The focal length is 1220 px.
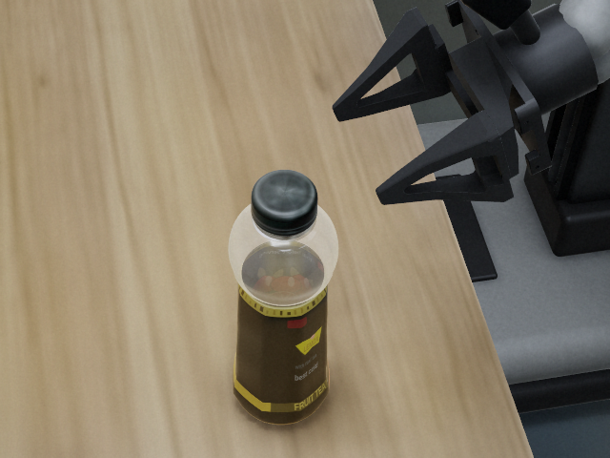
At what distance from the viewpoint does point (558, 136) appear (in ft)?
5.515

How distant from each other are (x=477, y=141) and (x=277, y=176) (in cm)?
14.0

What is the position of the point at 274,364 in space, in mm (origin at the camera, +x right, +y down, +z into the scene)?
(-22, 94, 844)

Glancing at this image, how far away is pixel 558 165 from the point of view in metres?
1.714

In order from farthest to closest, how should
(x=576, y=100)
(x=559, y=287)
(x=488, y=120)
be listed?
(x=559, y=287) → (x=576, y=100) → (x=488, y=120)

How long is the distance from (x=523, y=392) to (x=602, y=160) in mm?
346

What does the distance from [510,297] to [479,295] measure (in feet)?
0.141

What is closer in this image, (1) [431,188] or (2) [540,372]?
(1) [431,188]

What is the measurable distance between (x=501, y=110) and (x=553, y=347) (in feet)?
3.430

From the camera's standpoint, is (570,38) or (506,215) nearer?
(570,38)

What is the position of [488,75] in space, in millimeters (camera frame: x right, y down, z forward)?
(105, -88, 698)

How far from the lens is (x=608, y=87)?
5.050 ft

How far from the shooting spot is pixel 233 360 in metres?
0.919

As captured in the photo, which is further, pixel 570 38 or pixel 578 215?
pixel 578 215

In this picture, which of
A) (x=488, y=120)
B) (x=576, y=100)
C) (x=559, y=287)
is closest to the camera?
(x=488, y=120)

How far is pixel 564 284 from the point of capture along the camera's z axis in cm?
173.4

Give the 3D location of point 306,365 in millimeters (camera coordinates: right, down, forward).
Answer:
(1, 96, 852)

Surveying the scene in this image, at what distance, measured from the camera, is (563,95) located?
2.347ft

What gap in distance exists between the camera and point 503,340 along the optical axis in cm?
167.3

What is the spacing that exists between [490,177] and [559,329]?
3.339ft

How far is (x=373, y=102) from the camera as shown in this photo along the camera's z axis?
2.494 feet

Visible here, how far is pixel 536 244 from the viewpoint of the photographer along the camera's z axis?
5.837 feet

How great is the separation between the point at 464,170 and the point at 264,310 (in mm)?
1110
